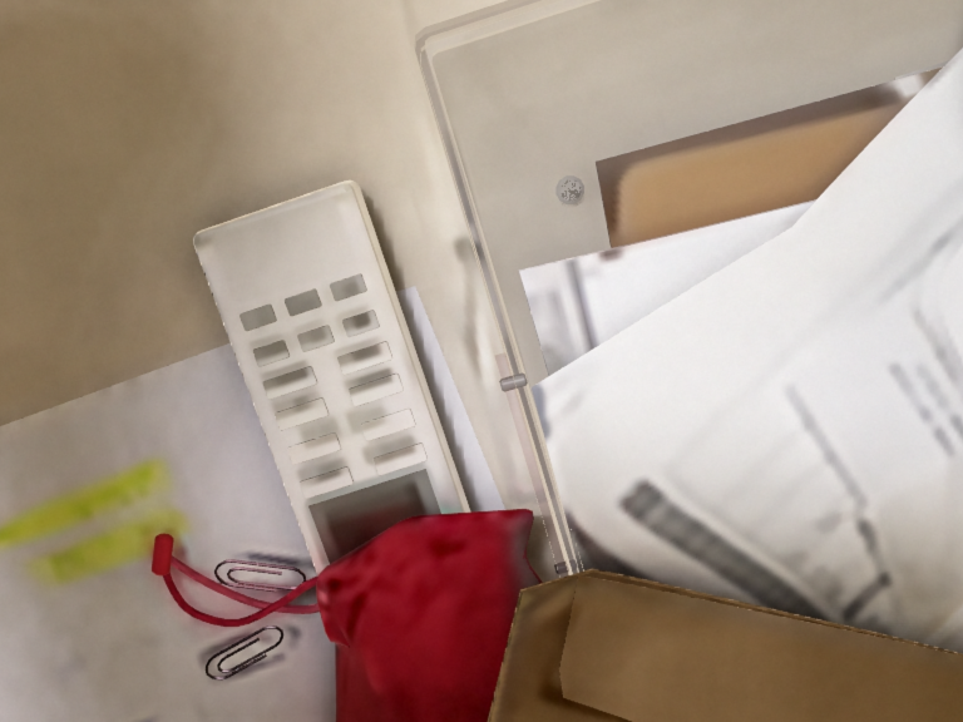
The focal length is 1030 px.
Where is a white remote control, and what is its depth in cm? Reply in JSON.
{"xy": [375, 399], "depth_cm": 27.3}
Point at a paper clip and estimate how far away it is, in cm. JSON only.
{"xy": [270, 572], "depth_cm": 30.6}
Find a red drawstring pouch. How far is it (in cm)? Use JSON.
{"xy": [434, 616], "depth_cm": 26.9}
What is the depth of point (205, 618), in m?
0.309
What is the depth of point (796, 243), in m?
0.238
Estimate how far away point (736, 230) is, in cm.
24.4
